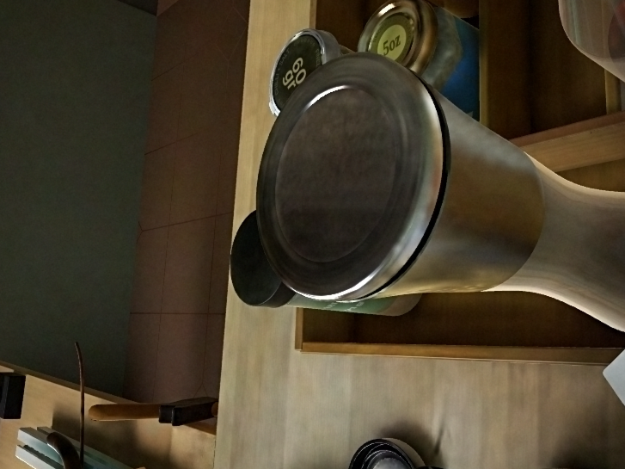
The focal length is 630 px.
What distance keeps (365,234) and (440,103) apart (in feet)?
0.112

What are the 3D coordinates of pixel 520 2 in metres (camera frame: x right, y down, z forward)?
(0.111, -0.124, 0.337)

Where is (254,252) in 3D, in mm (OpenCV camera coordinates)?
(-29, 9, 319)

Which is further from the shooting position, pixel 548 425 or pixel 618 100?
pixel 548 425

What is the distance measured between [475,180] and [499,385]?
0.700 ft

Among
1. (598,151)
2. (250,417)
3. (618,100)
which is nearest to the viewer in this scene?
(618,100)

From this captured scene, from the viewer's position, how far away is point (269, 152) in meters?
0.177

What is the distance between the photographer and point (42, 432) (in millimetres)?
901

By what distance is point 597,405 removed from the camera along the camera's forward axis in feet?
0.957

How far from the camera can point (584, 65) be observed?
313mm

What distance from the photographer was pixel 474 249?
0.158m

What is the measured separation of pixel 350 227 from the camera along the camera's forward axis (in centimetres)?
14.9

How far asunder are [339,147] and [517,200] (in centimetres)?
4.9

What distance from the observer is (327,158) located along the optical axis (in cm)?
15.9

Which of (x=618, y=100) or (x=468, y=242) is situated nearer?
(x=468, y=242)

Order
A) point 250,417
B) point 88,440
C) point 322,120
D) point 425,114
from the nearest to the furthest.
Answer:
point 425,114
point 322,120
point 250,417
point 88,440

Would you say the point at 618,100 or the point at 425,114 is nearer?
the point at 425,114

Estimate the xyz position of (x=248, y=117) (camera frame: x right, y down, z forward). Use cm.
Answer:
(-5.7, -10.3, 55.8)

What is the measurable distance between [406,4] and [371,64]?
175 millimetres

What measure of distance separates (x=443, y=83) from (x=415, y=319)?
0.450 feet

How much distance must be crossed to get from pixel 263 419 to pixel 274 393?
0.92 inches

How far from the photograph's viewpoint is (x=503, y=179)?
0.526 feet

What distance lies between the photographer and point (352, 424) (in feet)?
1.340
